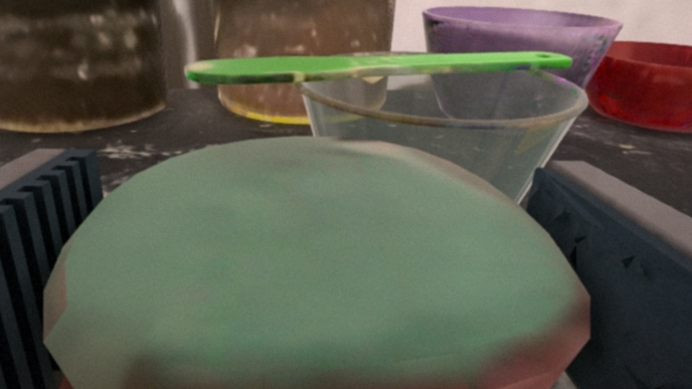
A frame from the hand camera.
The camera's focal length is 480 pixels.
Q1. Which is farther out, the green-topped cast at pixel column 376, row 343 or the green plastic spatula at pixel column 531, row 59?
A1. It's the green plastic spatula.

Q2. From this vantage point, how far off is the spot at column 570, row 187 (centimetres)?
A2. Estimated at 6.6cm.

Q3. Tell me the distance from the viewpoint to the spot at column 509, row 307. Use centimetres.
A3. It's about 5.0cm away.

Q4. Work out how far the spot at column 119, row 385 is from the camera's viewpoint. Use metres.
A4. Maybe 0.039m.

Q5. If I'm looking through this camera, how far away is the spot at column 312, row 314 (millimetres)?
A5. Close to 47mm.

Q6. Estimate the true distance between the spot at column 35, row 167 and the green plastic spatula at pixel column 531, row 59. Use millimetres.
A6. Looks like 181mm.

